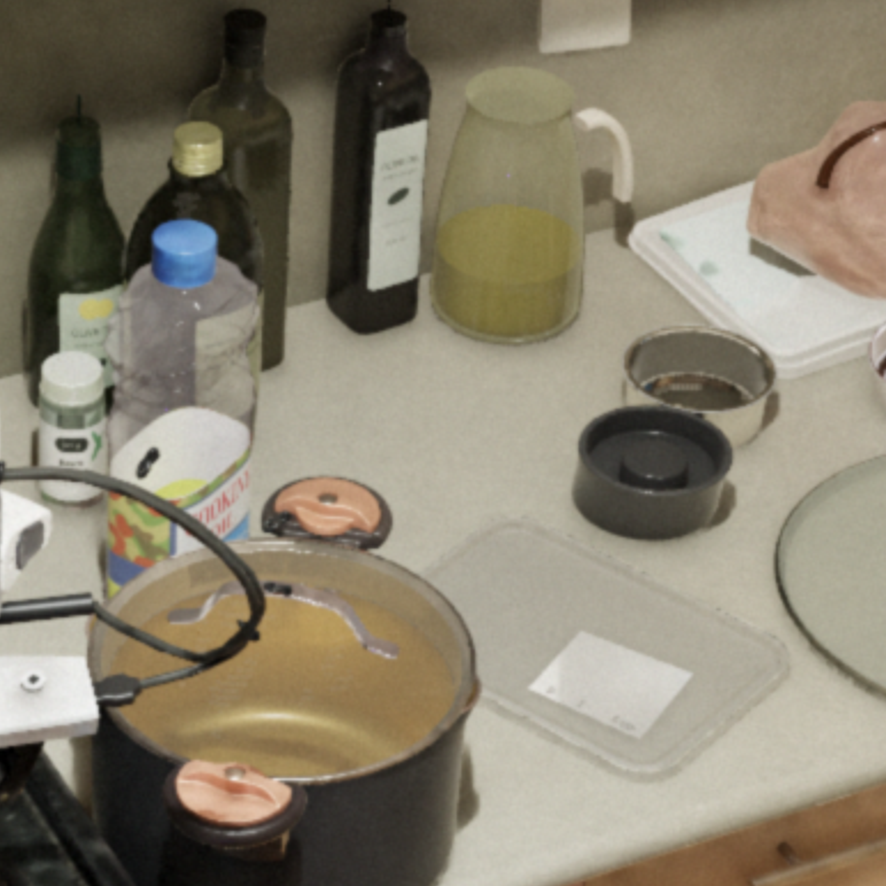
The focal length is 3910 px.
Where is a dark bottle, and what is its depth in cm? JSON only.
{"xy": [386, 249], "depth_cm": 277.7}
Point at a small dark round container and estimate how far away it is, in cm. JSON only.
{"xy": [630, 453], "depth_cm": 262.5}
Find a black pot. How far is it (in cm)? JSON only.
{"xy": [235, 859], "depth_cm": 224.9}
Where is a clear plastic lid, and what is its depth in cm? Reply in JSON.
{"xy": [657, 685], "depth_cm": 250.1}
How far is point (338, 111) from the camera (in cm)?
273.9
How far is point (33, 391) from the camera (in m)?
2.716
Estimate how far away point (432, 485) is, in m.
2.675
